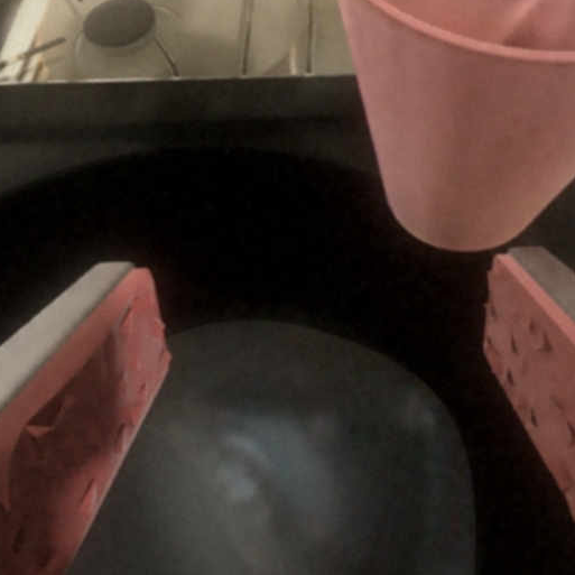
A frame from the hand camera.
<question>What left-right shift would put the TCP in line with the spot at (x=79, y=94)? Use mm.</question>
<answer>Left 162mm.</answer>
<question>Please report the left/right offset of the spot at (x=256, y=105) from the gripper. Use mm.</question>
<answer>Left 46mm.</answer>
<question>What advance is still needed to bring the fingertips level with the spot at (x=256, y=105)? Use mm.</question>
<answer>~296mm.</answer>
<question>In the picture from the camera on the wrist, what's the up/down difference between the spot at (x=256, y=105) and the gripper's direction line? Use mm.</question>
<answer>Up 5mm.</answer>
<question>What's the gripper-frame vertical offset between the gripper's line and the spot at (x=79, y=94)? Use mm.</question>
<answer>Up 12mm.</answer>
<question>gripper pushed 390mm where it points... still short of the spot at (x=79, y=94)?</question>
<answer>No.</answer>
